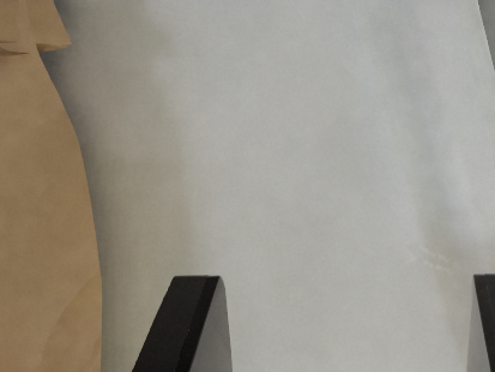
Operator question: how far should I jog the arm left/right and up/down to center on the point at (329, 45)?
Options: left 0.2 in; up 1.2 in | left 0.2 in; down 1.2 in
left 0.2 in; up 1.2 in
